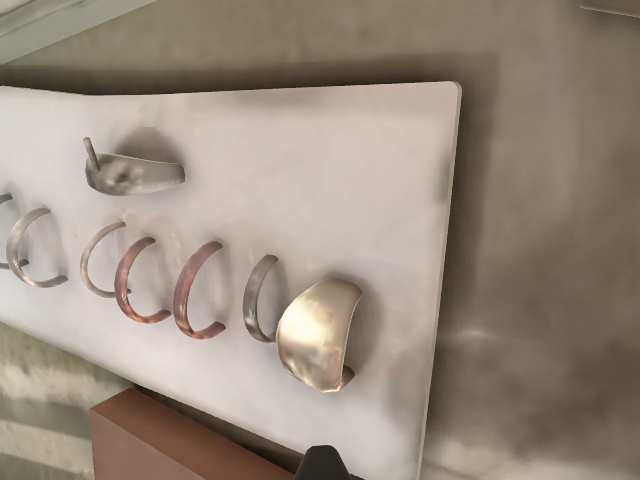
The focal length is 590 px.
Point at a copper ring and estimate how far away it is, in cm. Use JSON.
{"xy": [128, 256], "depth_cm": 13.1}
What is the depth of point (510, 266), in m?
0.10
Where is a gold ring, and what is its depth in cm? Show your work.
Location: (313, 322)
Endpoints: (312, 387), (322, 281)
Size in pixels = √((322 - 312)² + (387 - 281)²) = 106 px
Actual size ≈ 1.9 cm
Distance = focal length · actual size / size in pixels = 590 · 1.9 / 106 = 10.6 cm
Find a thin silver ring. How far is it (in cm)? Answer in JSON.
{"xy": [87, 251], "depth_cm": 13.4}
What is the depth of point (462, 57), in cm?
9.7
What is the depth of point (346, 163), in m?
0.10
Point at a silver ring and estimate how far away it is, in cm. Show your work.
Location: (100, 177)
Endpoints: (86, 162), (171, 187)
Size in pixels = √((171 - 86)² + (187 - 162)²) = 89 px
Actual size ≈ 1.7 cm
Distance = focal length · actual size / size in pixels = 590 · 1.7 / 89 = 11.3 cm
